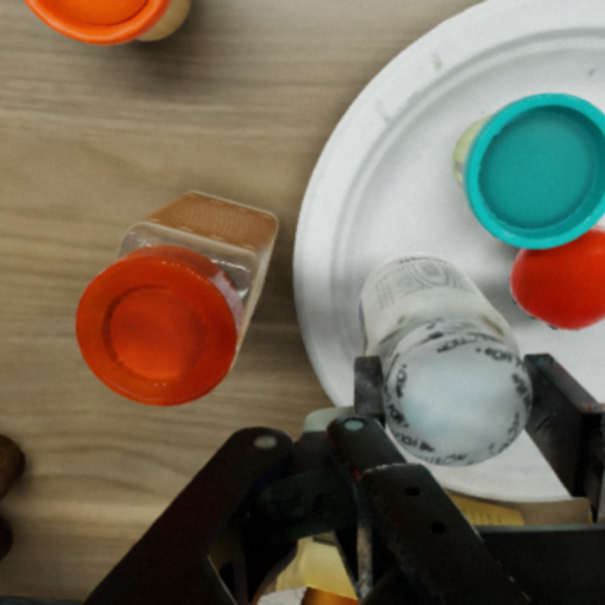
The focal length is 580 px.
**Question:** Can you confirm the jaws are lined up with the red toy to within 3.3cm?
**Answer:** no

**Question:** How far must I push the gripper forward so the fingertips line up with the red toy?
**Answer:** 5.9cm more.

